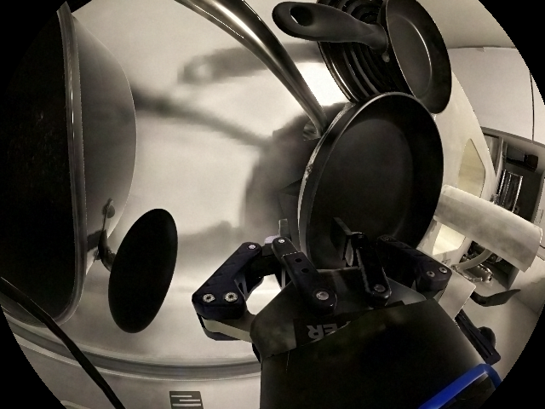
the white paper towel roll at (x=476, y=223) depth value (cm) = 25.6
depth reading for the small black frying pan at (x=405, y=62) (cm) = 19.9
sensor-to-pixel (x=398, y=185) distance (cm) = 26.7
farther from lens, the dark green spatula at (x=476, y=296) or pixel (x=140, y=262) = dark green spatula at (x=476, y=296)
3D dist the small black frying pan at (x=405, y=62) to the white paper towel roll at (x=476, y=223) (cm) = 33.9
